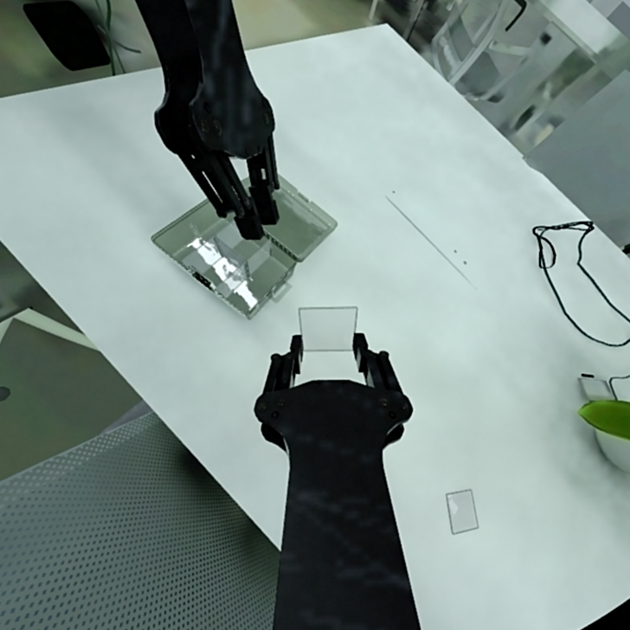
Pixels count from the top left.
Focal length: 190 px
> I need to know: is the short clear divider at (317, 334) nearer the camera than the white power adapter at (595, 388) is? Answer yes or no.
yes
> The short clear divider at (317, 334) and the white power adapter at (595, 388): distance (inches)?
It's about 25.9 inches.
> Estimate the distance between the camera and point (202, 331). (Unit: inches)
Point (202, 331) sits about 10.9 inches away.
> Work out how far point (589, 545) is from the camera's viewpoint. (Unit: inches)
It's roughly 12.5 inches from the lens.
